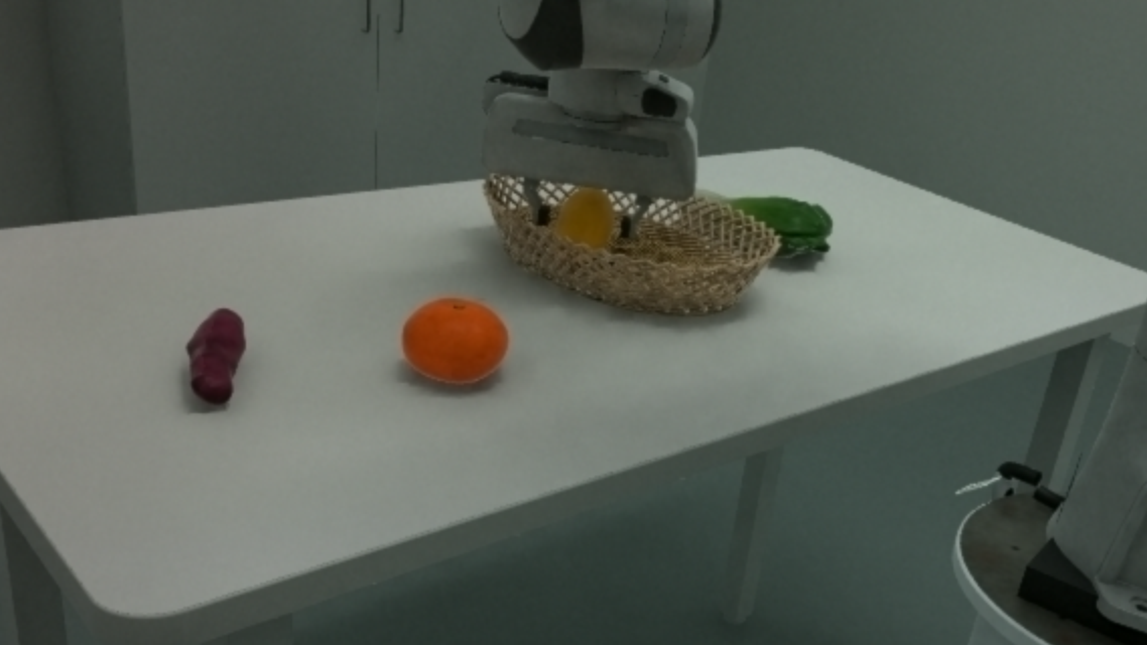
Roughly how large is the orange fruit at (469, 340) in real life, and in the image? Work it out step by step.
True size ~ 7.7 cm
Edges: (401, 340), (509, 340)
Apparent size = 509 - 401 = 108 px
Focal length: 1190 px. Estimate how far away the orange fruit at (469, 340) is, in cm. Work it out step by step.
Distance = focal length * true size / apparent size = 1190 * 7.7 / 108 = 84.8 cm
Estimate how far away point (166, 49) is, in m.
2.58
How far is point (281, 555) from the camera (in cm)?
65.2
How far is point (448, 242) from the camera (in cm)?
114.8
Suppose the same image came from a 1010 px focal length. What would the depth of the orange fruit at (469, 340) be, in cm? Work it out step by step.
Distance = focal length * true size / apparent size = 1010 * 7.7 / 108 = 72.0 cm
